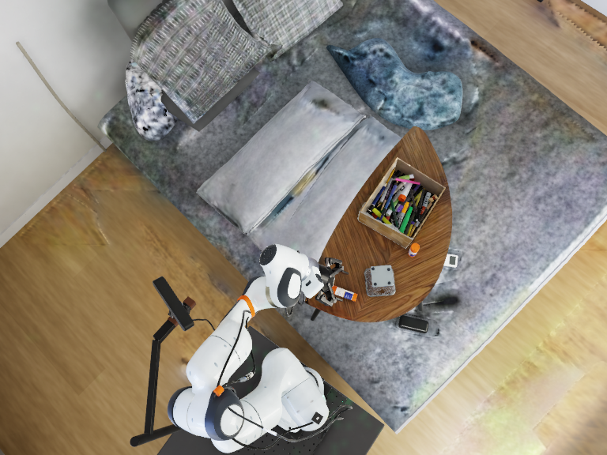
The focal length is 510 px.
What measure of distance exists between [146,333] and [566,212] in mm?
2196

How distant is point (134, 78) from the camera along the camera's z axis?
99.85 inches

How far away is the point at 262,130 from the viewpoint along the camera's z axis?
2.34 m

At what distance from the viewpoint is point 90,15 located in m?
2.40

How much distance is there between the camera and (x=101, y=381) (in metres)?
2.75

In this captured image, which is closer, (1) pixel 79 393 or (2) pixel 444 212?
(2) pixel 444 212

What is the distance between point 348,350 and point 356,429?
42.7 cm

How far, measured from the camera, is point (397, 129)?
2.44 meters

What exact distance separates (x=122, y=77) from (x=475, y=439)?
8.736 feet

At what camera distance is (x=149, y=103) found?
8.122ft

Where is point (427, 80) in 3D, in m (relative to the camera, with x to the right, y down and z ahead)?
(0.588, -0.693, 2.410)

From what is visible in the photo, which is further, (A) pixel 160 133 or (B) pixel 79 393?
(B) pixel 79 393

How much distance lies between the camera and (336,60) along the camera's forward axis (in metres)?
2.55

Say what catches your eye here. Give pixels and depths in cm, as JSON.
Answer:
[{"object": "cushion", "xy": [175, 47], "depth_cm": 221.4}, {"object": "black case", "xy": [416, 323], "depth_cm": 215.5}, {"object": "grey pillow", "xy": [256, 165], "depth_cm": 225.0}, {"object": "teal cloth", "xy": [438, 92], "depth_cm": 240.0}]

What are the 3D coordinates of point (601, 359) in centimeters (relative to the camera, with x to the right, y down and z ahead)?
(150.6, 66.4, 257.5)

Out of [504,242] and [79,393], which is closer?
[504,242]

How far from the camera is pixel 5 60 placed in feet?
7.32

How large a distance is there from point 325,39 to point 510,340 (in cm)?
181.7
